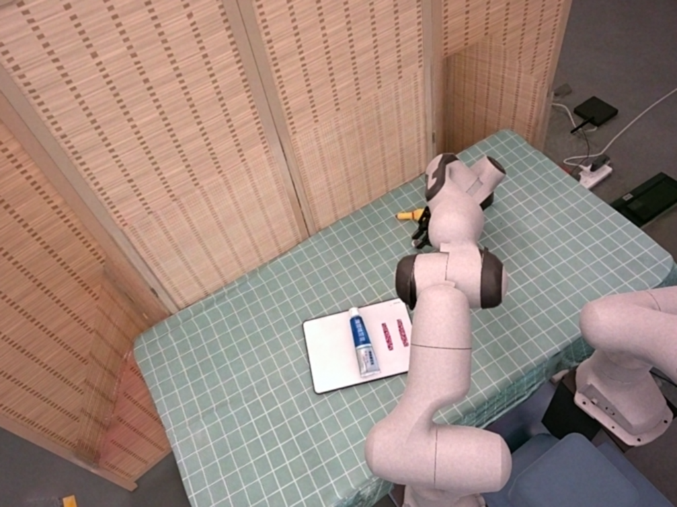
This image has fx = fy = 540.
[request] What's the depth of the power strip @ column 601, row 169 in this frame?
[reply] ~8.6 feet.
[request] How far away from the viewer does the router @ column 604, row 113 sit?
[reply] ~9.2 feet.
[request] Looking at this photo, what's the depth of pixel column 570, row 236?
[reply] ~5.2 feet.
[request] Depth estimate for pixel column 517, row 245, please.
[reply] ~5.2 feet.
